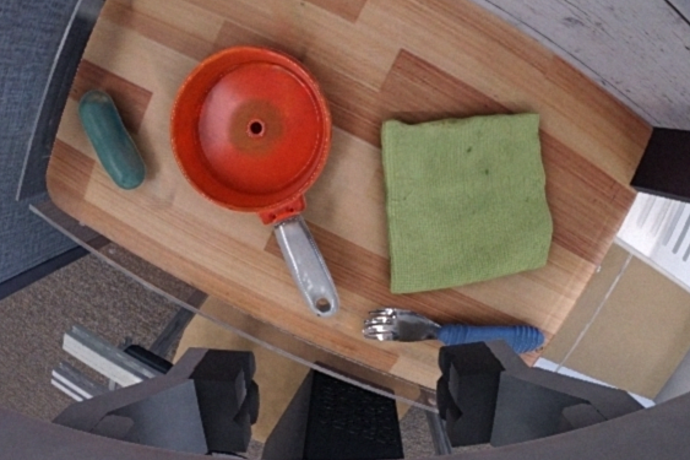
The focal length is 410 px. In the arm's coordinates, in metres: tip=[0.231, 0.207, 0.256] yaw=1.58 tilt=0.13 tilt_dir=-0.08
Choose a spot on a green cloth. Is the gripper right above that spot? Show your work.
Green cloth: pixel (455, 232)
Where the gripper would land: (347, 208)
Gap right in the image ≈ 0.064 m
Gap up in the image ≈ -0.013 m
Image right, in the arm's axes = (cos(yaw), sin(yaw)) = (cos(1.58), sin(1.58)) = (-0.009, 1.000)
Image up, in the arm's axes = (-sin(yaw), cos(yaw)) = (-1.000, -0.009)
Move = gap right × image right + gap up × image up = 0.064 × (-0.009, 1.000) + (-0.013) × (-1.000, -0.009) = (0.012, 0.064) m
Target = tip + move = (0.231, 0.207) + (0.012, 0.064) = (0.243, 0.271) m
Length of the move = √(0.012² + 0.064²) = 0.065 m
Lined up (within 0.02 m)? 0.065 ≥ 0.02, so no
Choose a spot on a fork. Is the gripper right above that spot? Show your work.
Fork: pixel (416, 328)
Where the gripper would land: (347, 208)
Gap right in the image ≈ 0.044 m
Gap up in the image ≈ -0.082 m
Image right, in the arm's axes = (cos(yaw), sin(yaw)) = (cos(1.58), sin(1.58)) = (-0.009, 1.000)
Image up, in the arm's axes = (-sin(yaw), cos(yaw)) = (-1.000, -0.009)
Move = gap right × image right + gap up × image up = 0.044 × (-0.009, 1.000) + (-0.082) × (-1.000, -0.009) = (0.082, 0.045) m
Target = tip + move = (0.231, 0.207) + (0.082, 0.045) = (0.313, 0.252) m
Length of the move = √(0.082² + 0.045²) = 0.094 m
Lined up (within 0.02 m)? 0.094 ≥ 0.02, so no
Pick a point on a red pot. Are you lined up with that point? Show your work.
Red pot: pixel (235, 122)
Where the gripper would land: (347, 208)
Gap right in the image ≈ -0.065 m
Gap up in the image ≈ 0.055 m
Image right, in the arm's axes = (cos(yaw), sin(yaw)) = (cos(1.58), sin(1.58)) = (-0.009, 1.000)
Image up, in the arm's axes = (-sin(yaw), cos(yaw)) = (-1.000, -0.009)
Move = gap right × image right + gap up × image up = -0.065 × (-0.009, 1.000) + 0.055 × (-1.000, -0.009) = (-0.054, -0.065) m
Target = tip + move = (0.231, 0.207) + (-0.054, -0.065) = (0.177, 0.142) m
Length of the move = √((-0.054)² + (-0.065)²) = 0.085 m
Lined up (within 0.02 m)? 0.085 ≥ 0.02, so no
